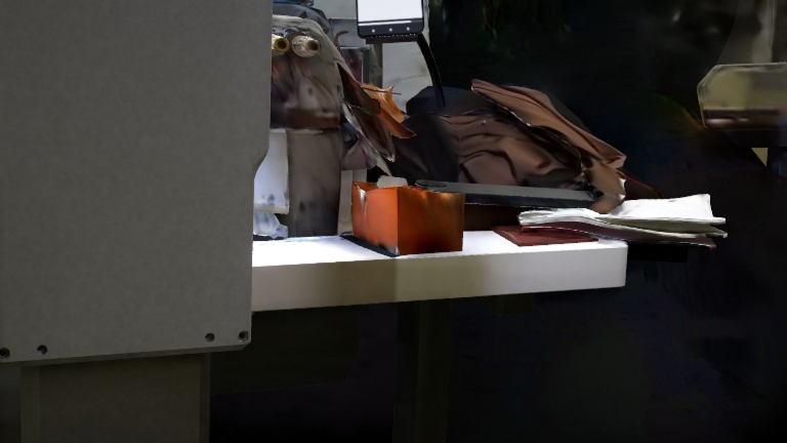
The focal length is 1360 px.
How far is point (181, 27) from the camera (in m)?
0.824
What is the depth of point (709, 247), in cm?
124.0
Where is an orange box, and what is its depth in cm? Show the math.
Location: (400, 208)
Edge pixels: (405, 255), (408, 185)
Size in pixels = sqrt((408 - 405)^2 + (255 - 185)^2) = 70 px
Real size ≈ 5.9 cm
Depth = focal length * real size / size in pixels = 1360 * 5.9 / 70 = 114.6 cm
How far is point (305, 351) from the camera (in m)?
1.462
